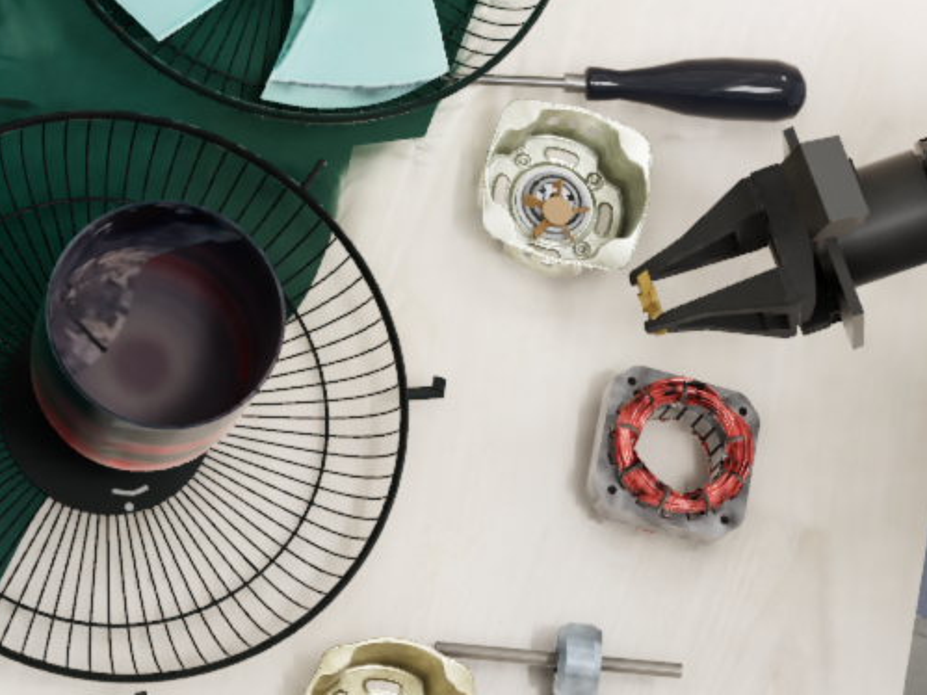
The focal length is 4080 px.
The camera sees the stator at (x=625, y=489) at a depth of 2.1 m.
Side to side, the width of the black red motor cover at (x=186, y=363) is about 0.1 m.
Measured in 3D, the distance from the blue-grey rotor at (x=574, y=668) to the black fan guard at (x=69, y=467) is 0.3 m.
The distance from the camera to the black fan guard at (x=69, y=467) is 2.0 m.
